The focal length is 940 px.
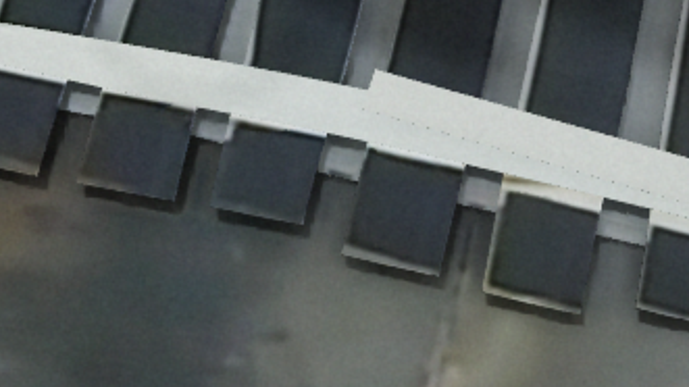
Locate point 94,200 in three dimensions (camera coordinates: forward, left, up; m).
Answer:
(0.248, 0.066, -0.002)

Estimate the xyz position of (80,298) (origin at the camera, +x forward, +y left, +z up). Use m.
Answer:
(0.241, 0.068, -0.027)

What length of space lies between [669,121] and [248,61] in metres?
0.108

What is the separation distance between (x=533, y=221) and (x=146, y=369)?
103 millimetres

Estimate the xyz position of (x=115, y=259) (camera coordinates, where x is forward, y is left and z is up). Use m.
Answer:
(0.244, 0.060, -0.017)

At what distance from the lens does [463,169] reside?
239 millimetres

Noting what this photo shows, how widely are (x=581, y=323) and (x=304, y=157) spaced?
0.080m

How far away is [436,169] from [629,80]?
2.20 inches

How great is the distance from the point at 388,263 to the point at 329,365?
2.9 cm

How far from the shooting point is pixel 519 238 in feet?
0.768

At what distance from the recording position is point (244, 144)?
244 millimetres

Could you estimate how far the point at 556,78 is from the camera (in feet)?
0.797

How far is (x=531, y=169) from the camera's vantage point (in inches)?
9.35

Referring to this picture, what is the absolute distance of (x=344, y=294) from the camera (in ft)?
0.780

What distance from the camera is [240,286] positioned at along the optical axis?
24.0cm

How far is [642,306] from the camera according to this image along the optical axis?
0.228 metres

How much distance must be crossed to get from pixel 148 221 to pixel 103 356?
36 mm

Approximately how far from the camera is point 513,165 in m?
0.238
